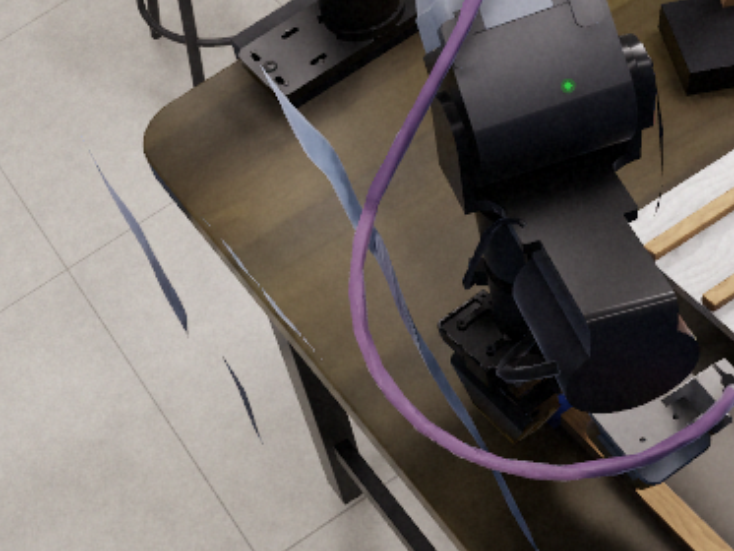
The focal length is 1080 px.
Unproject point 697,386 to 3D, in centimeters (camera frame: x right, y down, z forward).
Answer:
(15.0, 5.2, 56.6)

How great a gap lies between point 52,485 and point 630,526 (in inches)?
41.51

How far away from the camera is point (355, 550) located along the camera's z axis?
4.717 ft

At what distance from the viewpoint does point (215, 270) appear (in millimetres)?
1698

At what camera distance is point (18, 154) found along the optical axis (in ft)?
6.19

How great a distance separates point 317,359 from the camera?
2.439 ft

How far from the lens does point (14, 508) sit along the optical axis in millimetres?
1508

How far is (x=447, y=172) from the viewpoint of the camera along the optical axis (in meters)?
0.52

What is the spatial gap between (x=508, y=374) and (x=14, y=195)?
1497 millimetres

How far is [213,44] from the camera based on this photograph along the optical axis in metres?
1.71

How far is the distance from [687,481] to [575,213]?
0.24 metres

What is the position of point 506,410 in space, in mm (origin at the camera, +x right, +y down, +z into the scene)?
(72, 73, 631)

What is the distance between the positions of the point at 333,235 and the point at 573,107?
1.120 feet

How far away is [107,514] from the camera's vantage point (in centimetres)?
149.1

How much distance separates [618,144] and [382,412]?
10.43 inches

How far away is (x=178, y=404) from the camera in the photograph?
1.57m

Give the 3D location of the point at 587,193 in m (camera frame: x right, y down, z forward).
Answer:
(0.092, -0.036, 0.506)
